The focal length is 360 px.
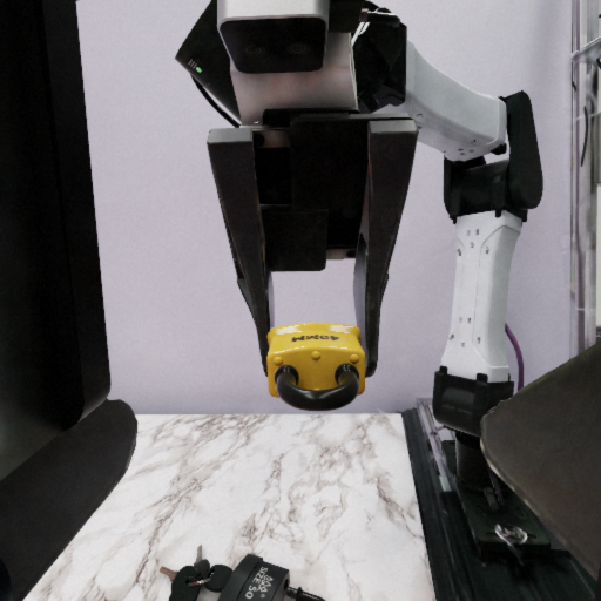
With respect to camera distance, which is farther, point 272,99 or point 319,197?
point 319,197

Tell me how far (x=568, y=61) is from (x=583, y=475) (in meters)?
0.842

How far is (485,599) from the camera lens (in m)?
0.330

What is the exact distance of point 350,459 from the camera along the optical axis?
57.4 cm

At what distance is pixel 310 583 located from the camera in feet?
1.188

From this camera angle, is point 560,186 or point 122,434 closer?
point 122,434

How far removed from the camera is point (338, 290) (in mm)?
767

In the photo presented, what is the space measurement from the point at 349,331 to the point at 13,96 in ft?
0.567

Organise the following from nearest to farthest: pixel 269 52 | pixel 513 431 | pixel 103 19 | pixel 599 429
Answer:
pixel 599 429 → pixel 513 431 → pixel 269 52 → pixel 103 19

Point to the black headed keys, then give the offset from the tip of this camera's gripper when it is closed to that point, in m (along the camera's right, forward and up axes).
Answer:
(201,573), offset (-0.104, 0.258, -0.247)

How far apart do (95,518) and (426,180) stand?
77.7 centimetres

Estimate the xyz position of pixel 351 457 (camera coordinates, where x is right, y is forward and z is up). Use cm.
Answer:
(8.2, 58.0, -25.1)

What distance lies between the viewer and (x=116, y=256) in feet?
2.792

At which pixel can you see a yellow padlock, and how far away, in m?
(310, 358), 0.159 m

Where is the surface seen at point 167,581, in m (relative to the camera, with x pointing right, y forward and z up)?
(-0.139, 0.379, -0.294)

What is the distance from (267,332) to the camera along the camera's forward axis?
18.8 centimetres

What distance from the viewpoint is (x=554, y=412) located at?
0.261 feet

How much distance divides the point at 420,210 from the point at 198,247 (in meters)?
0.479

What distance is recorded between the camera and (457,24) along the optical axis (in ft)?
2.180
